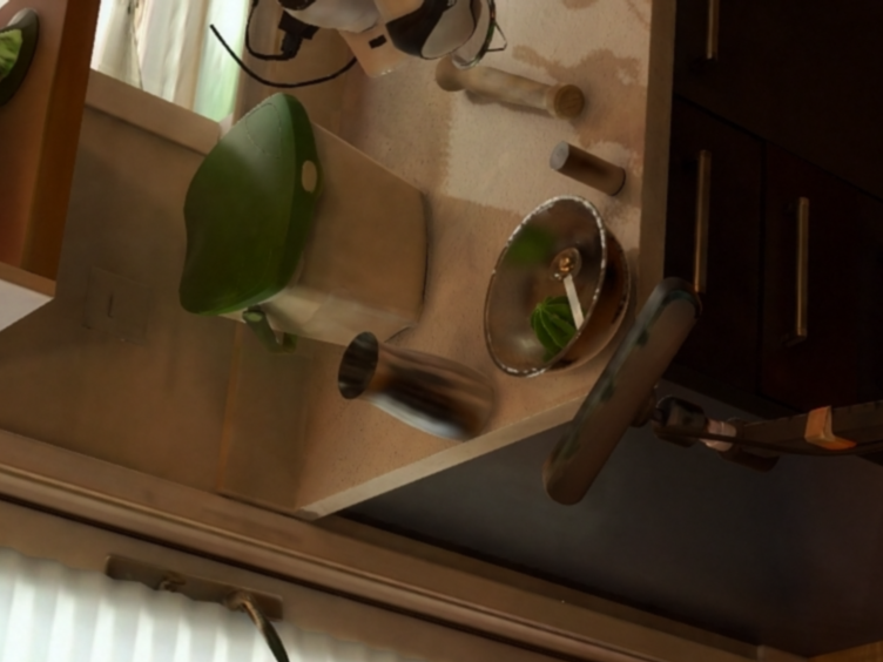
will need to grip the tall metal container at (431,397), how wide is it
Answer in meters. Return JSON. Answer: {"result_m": 0.08}
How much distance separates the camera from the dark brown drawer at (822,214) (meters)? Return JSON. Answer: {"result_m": 2.43}
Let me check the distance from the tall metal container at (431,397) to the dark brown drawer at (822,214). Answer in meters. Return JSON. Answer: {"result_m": 0.52}
